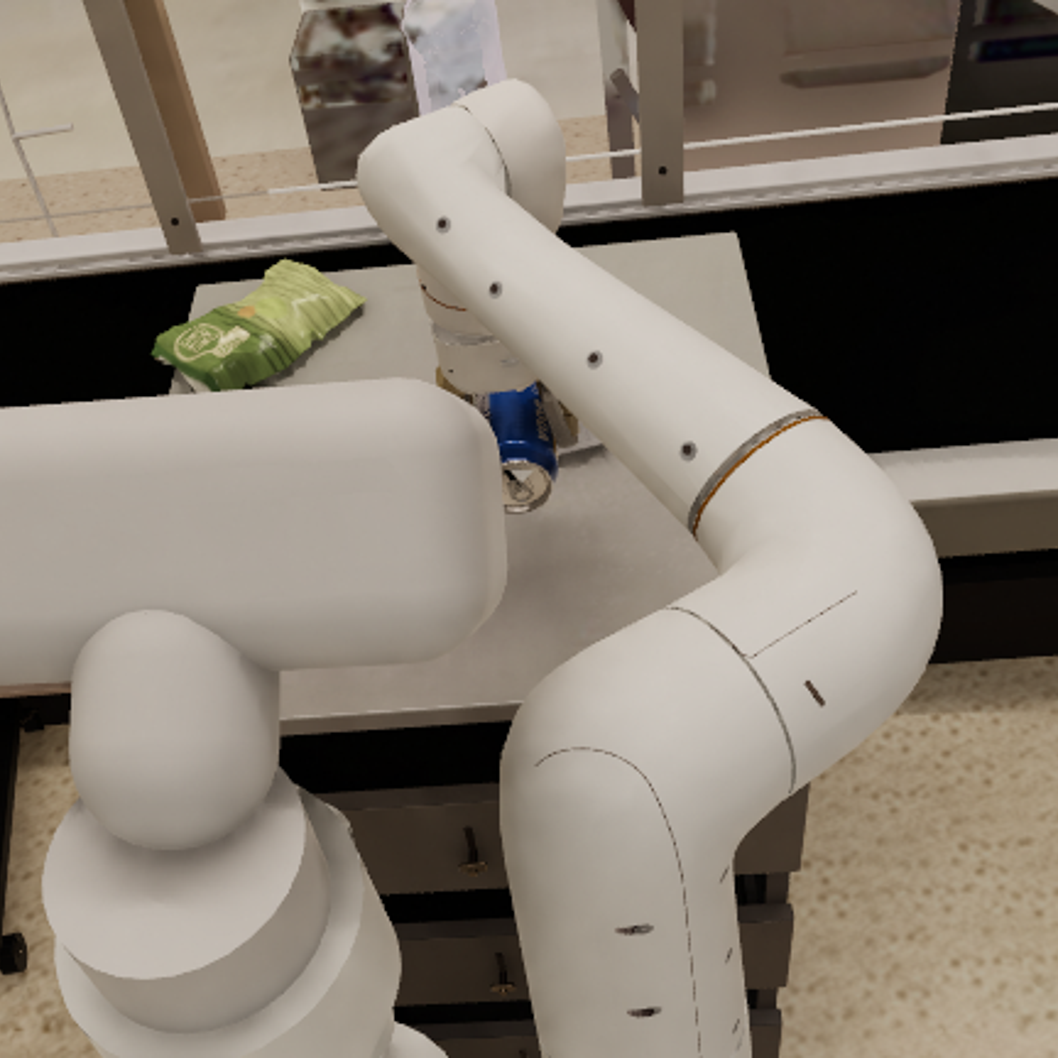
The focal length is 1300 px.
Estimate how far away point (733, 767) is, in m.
0.539
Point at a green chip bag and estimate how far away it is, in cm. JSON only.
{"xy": [314, 304], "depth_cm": 132.7}
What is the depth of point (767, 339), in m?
1.606
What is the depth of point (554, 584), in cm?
107.1
